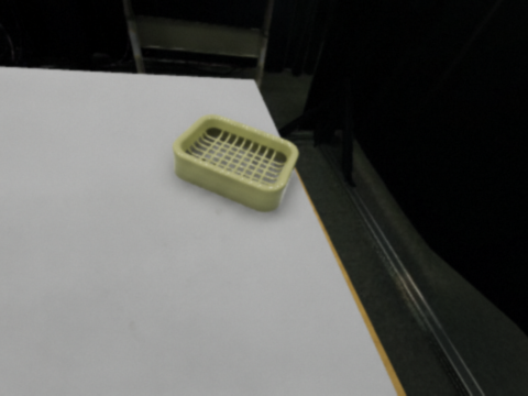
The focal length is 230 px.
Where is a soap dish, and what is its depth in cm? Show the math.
Position in the image: (231, 188)
Endpoints: (178, 136), (289, 182)
Apparent size = sqrt((289 - 178)^2 + (182 - 136)^2) = 120 px
Physical size: about 12.4 cm
Distance = focal length * physical size / apparent size = 230 * 12.4 / 120 = 23.8 cm
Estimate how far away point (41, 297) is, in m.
0.162
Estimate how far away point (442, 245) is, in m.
1.016
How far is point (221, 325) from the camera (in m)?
0.169
